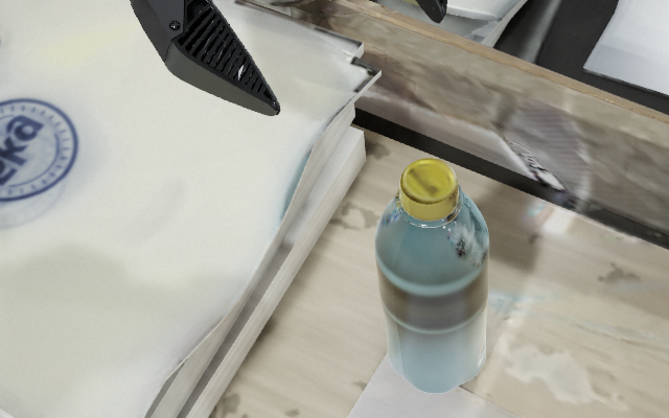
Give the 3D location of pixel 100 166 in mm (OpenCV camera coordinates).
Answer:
(-133, -24, 713)

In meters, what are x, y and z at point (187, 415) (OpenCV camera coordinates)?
(-0.083, 0.116, 0.705)

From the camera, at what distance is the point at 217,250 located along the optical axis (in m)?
0.678

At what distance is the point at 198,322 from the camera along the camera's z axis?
0.654m

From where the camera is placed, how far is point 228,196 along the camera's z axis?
0.694 meters

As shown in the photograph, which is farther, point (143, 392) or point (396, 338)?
point (396, 338)

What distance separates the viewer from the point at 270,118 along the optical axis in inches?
27.95

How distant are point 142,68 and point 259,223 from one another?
0.414 ft

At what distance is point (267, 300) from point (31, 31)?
215mm

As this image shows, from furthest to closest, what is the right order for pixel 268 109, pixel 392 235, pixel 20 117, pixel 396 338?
pixel 20 117 > pixel 396 338 > pixel 392 235 > pixel 268 109

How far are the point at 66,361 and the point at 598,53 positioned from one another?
1.428ft

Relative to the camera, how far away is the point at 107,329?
2.134 feet

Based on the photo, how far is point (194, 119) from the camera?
28.23 inches

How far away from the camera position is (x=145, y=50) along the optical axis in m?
0.740

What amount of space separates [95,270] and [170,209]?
54 mm

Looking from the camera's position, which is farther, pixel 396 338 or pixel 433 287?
pixel 396 338

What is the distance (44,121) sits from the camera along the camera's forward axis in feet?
2.396
